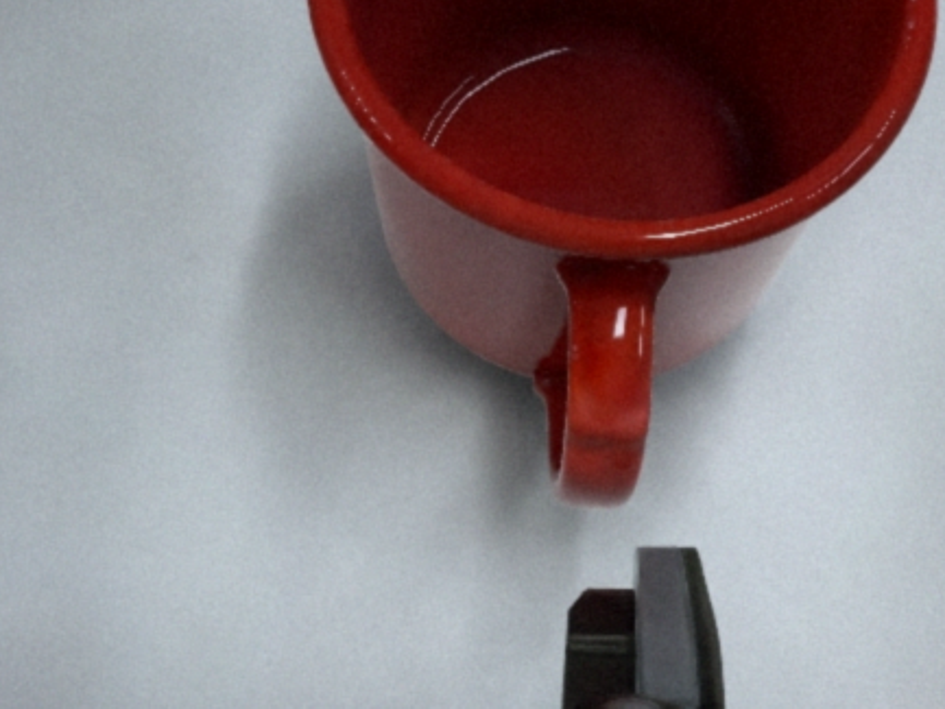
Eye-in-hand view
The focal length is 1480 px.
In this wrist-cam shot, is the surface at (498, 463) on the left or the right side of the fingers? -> left
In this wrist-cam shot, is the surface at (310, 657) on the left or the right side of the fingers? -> left
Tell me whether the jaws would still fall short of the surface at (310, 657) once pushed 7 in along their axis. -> No.
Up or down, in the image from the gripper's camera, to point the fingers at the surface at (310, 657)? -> down
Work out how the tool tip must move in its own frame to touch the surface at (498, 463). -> Left by 2.0 in / down by 0.8 in / forward by 4.1 in.
